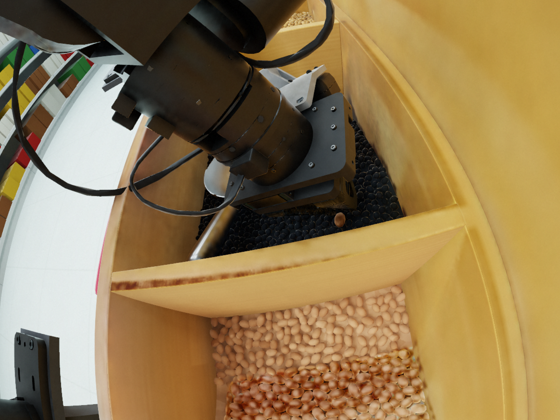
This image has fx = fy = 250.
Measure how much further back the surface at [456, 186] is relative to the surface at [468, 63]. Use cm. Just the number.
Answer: 3.4
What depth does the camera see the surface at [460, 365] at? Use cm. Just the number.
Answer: 11.9
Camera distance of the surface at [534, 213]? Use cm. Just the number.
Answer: 7.2
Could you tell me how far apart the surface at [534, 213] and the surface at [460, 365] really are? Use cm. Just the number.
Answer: 11.8
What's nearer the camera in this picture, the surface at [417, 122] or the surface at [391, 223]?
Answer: surface at [391, 223]
